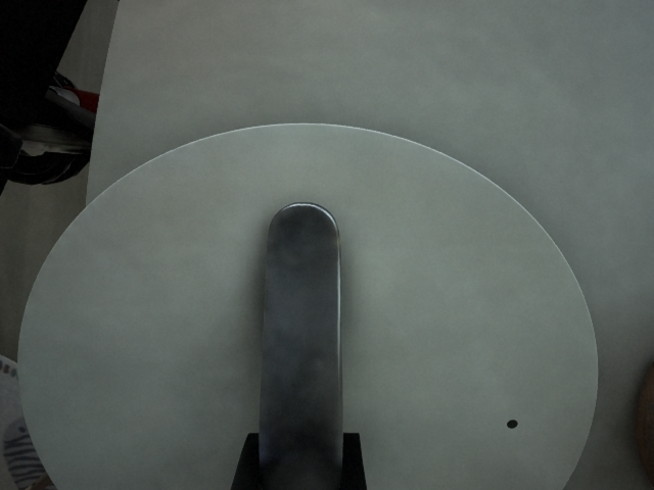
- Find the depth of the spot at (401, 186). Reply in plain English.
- Seen from the camera, the spot at (401, 186) lies at a depth of 86mm.
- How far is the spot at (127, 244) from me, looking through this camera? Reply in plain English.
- From the look of it, the spot at (127, 244) is 90mm from the camera.
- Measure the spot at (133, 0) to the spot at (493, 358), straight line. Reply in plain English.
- Taking depth into account, the spot at (133, 0) and the spot at (493, 358) are 182mm apart.
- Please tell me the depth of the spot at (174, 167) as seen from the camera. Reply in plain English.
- Relative to the camera, the spot at (174, 167) sits at a depth of 85mm.
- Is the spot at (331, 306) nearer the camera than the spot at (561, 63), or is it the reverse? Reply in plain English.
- Comparing the spot at (331, 306) with the spot at (561, 63), the nearer to the camera is the spot at (331, 306).
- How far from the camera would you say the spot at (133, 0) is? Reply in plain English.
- The spot at (133, 0) appears at a camera distance of 112mm.
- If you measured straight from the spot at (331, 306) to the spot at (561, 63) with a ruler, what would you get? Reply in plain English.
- The distance of the spot at (331, 306) from the spot at (561, 63) is about 122mm.
